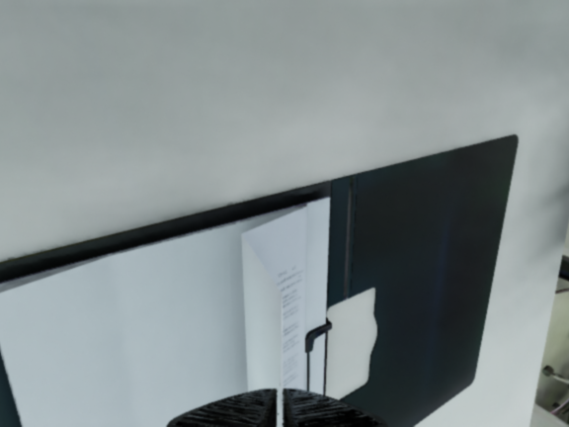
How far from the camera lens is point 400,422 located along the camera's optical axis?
51.7 centimetres

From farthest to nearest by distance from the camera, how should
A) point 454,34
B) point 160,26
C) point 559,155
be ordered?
point 559,155, point 454,34, point 160,26

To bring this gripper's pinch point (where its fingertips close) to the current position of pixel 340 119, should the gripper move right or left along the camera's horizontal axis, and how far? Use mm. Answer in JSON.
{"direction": "right", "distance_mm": 41}

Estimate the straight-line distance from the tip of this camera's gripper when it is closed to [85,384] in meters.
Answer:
0.140

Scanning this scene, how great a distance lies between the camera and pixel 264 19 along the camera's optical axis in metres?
0.270

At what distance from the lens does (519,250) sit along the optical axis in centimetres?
57.0

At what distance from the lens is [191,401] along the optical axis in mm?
312

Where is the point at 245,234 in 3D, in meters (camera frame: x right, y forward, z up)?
(-0.023, 0.276, -0.013)

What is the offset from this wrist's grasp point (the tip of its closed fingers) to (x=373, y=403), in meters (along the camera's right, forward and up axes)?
(0.091, 0.297, -0.122)

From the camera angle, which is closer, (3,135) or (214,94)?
(3,135)

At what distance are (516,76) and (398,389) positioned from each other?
33.6cm

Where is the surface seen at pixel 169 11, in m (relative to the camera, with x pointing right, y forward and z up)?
(-0.058, 0.237, 0.102)

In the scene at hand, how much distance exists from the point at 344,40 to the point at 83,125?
17.5 cm

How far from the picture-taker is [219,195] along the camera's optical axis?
288 mm

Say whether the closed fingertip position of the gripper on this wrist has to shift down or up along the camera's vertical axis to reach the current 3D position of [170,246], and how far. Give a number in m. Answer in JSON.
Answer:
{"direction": "up", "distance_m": 0.051}

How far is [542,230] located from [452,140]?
0.872 ft

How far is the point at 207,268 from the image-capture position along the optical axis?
0.937ft

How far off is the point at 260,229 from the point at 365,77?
5.35 inches

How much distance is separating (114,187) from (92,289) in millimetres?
55

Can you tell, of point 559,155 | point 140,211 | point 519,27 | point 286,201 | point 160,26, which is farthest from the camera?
point 559,155

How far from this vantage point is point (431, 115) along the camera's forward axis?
388 millimetres

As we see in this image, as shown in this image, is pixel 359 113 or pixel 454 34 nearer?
pixel 359 113

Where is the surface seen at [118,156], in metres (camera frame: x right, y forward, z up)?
(-0.087, 0.244, 0.030)

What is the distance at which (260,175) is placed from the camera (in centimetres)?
30.2

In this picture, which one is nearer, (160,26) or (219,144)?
(160,26)

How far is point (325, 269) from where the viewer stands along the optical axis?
349 mm

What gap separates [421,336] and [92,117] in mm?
390
